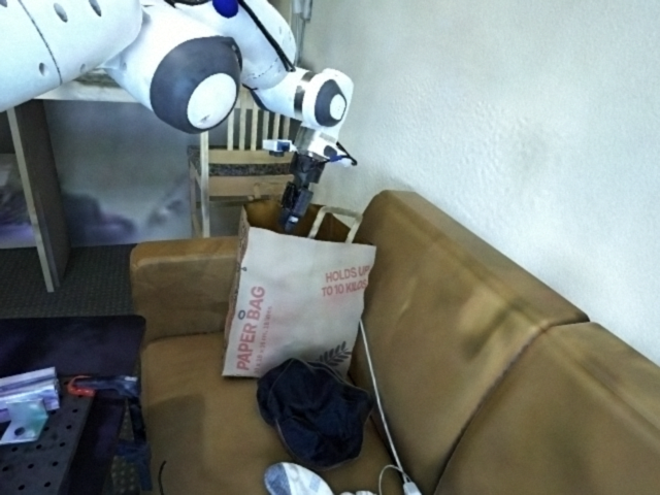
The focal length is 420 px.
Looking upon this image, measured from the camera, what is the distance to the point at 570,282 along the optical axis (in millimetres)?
752

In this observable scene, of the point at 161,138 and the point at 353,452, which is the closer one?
the point at 353,452

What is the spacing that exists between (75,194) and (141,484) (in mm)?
1913

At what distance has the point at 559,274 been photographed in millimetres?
772

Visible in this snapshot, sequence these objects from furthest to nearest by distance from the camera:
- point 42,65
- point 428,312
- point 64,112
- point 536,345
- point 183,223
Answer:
point 183,223 > point 64,112 > point 428,312 > point 536,345 > point 42,65

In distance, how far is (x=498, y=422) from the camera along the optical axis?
2.205 ft

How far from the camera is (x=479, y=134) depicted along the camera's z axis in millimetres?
938

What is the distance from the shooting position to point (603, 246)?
69.1 cm

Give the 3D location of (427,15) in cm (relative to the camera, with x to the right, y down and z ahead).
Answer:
(25.1, -59.6, 108.0)

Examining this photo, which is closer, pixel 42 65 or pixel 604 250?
pixel 42 65

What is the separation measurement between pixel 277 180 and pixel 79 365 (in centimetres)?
132.3

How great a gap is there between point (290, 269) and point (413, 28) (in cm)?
75.3

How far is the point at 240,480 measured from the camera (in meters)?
0.799

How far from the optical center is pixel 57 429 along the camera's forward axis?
1.746 ft

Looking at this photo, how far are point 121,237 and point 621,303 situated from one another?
2370 millimetres

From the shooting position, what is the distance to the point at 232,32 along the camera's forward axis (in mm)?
495

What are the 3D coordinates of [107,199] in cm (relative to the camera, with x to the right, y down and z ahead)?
(-119.0, -25.7, 224.4)
